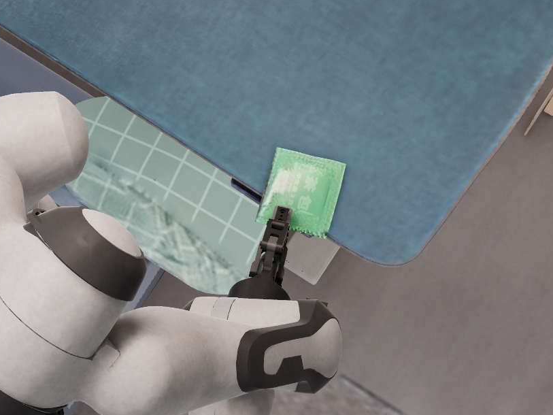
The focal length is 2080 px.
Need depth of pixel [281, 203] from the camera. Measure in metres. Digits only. 2.49
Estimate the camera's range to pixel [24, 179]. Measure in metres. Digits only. 2.12
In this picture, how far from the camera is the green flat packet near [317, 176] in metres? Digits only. 2.50
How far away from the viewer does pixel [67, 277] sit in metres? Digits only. 1.82
